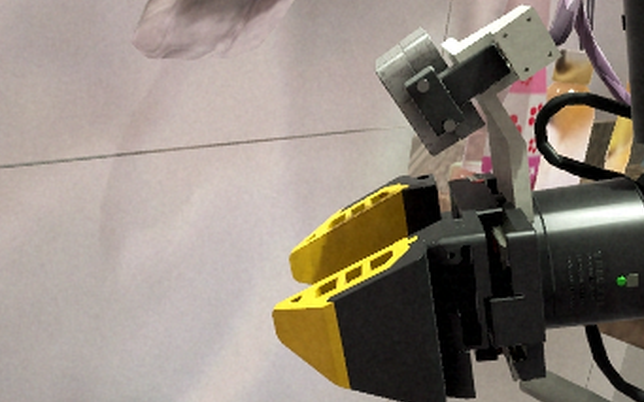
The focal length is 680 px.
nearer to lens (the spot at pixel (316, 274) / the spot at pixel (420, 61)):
spot at pixel (420, 61)
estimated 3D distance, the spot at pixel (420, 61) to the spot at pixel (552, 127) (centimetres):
39.7
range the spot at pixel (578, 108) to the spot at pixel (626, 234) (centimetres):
38.0
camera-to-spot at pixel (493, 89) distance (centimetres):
24.5
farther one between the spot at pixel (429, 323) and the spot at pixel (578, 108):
spot at pixel (578, 108)
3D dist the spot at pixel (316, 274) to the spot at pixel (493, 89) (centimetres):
12.6
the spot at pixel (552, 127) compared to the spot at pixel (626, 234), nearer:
spot at pixel (626, 234)
